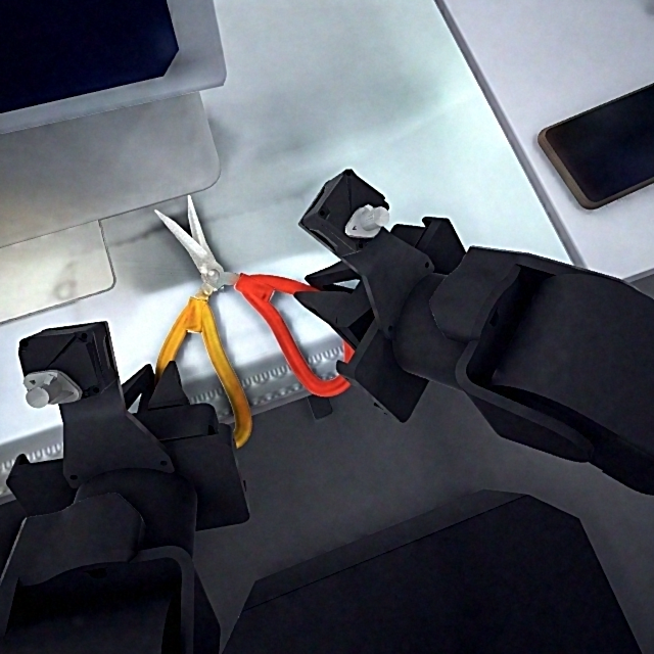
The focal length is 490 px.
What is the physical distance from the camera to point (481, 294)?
0.22 meters

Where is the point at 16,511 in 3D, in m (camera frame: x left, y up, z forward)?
(0.624, -0.371, 0.990)

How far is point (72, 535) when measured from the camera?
193 millimetres

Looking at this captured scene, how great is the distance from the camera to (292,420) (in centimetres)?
106.1

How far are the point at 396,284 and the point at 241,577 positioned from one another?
0.92 meters

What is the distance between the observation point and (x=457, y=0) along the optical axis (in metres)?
0.43

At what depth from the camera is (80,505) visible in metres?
0.20

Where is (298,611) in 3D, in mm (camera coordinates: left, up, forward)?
(42, -424, 734)

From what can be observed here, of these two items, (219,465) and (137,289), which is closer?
(219,465)

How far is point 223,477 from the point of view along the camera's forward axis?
24.3cm

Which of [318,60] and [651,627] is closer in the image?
[318,60]

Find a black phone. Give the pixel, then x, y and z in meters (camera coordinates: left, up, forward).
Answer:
[606,174], at (-0.214, 0.117, 0.378)

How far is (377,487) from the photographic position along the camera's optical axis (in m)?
1.03

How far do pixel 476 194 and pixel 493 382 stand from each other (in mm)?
213

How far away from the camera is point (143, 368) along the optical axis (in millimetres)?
311

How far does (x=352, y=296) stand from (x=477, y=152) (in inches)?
7.97

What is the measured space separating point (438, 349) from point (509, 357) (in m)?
0.03

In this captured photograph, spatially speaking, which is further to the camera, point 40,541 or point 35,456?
point 35,456
